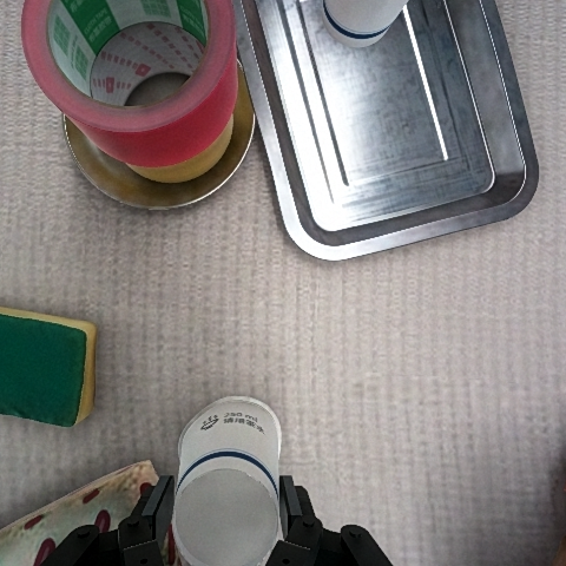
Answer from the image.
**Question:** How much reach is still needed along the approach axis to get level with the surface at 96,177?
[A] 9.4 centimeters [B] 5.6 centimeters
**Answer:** [B] 5.6 centimeters

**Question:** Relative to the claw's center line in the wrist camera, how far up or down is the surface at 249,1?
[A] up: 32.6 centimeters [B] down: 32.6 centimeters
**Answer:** [A] up: 32.6 centimeters

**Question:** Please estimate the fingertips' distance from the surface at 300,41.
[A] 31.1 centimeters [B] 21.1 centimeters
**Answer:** [A] 31.1 centimeters

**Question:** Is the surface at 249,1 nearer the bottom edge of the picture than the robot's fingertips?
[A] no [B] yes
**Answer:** [A] no

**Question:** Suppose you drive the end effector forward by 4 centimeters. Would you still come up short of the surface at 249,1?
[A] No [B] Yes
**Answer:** [B] Yes

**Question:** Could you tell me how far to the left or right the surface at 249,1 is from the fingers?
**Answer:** right: 1.3 centimeters

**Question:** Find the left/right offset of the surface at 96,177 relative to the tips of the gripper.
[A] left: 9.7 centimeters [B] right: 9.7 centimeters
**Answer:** [A] left: 9.7 centimeters

